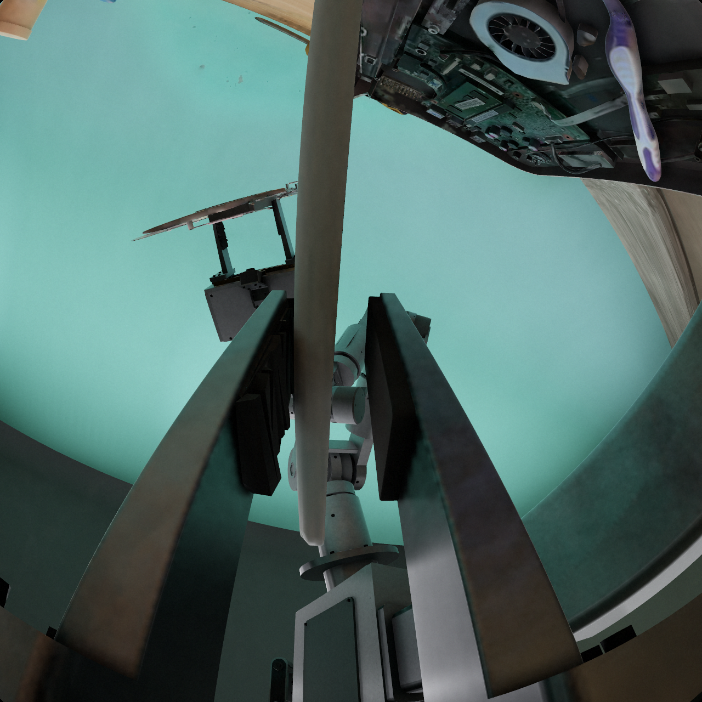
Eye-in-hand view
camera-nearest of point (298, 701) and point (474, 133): point (474, 133)
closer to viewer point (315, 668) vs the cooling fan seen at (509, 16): the cooling fan seen at (509, 16)
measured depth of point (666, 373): 22.1 centimetres
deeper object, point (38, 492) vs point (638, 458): point (38, 492)
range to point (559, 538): 24.9 centimetres
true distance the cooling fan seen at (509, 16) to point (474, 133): 17.9 centimetres
